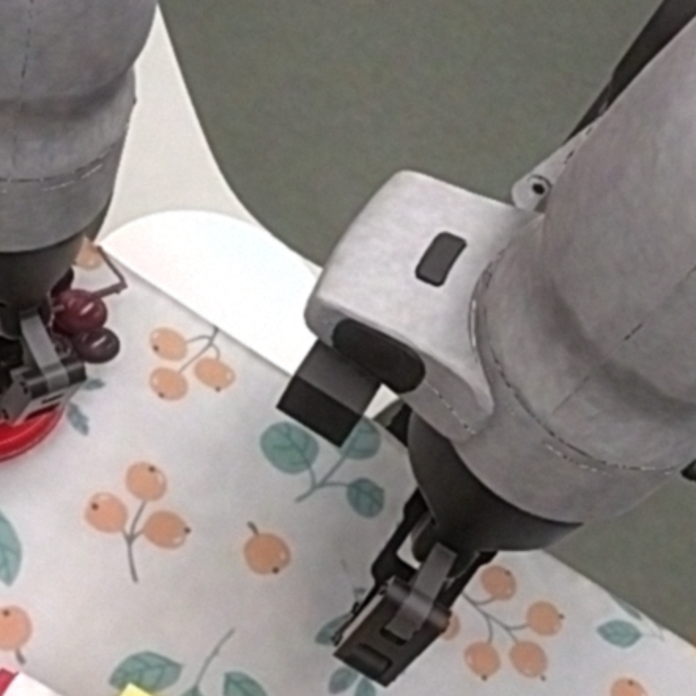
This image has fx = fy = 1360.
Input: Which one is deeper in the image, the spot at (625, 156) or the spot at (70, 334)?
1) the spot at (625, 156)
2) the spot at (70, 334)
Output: 2) the spot at (70, 334)
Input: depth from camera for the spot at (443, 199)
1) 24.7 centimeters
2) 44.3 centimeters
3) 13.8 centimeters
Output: 2) 44.3 centimeters
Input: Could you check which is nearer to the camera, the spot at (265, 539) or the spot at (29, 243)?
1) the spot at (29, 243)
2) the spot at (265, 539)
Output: 1) the spot at (29, 243)
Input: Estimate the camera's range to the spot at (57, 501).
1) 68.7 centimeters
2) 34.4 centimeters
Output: 1) 68.7 centimeters
